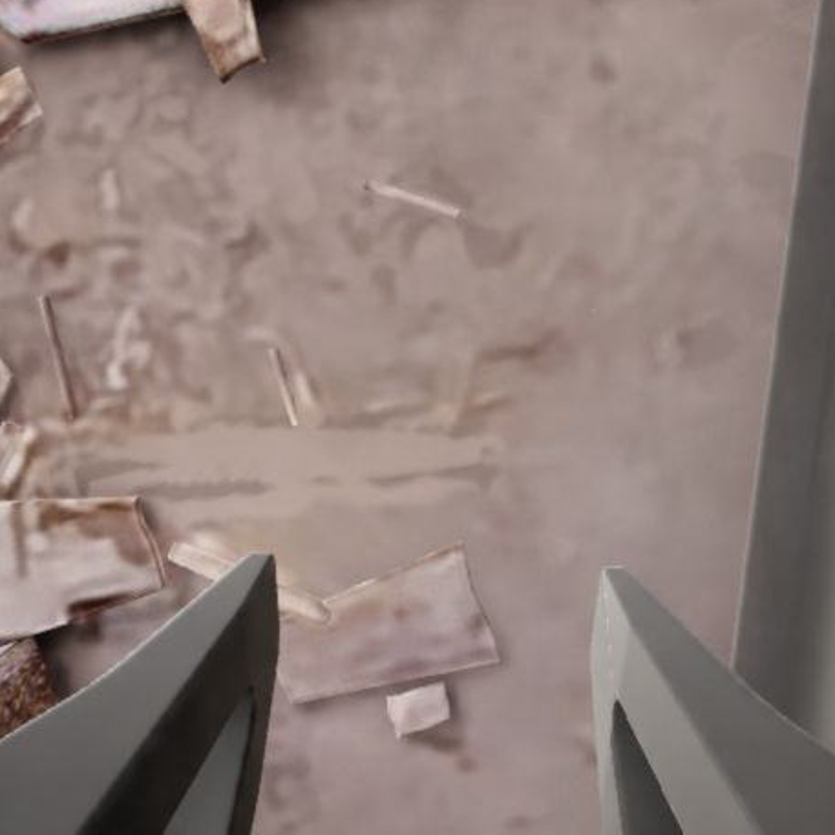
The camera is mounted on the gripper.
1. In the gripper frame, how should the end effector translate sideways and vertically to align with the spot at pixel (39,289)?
Left 10.9 cm, down 2.8 cm.
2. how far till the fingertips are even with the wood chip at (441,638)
11.1 cm.
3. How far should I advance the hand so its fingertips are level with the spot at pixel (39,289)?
14.9 cm.
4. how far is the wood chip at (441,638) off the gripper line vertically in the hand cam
Down 11.4 cm.
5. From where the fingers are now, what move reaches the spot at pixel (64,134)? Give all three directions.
Left 10.2 cm, up 0.9 cm, forward 16.7 cm.
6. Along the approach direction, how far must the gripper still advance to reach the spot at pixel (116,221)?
15.7 cm.
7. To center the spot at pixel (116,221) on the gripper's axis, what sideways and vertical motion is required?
Left 8.9 cm, down 1.2 cm.
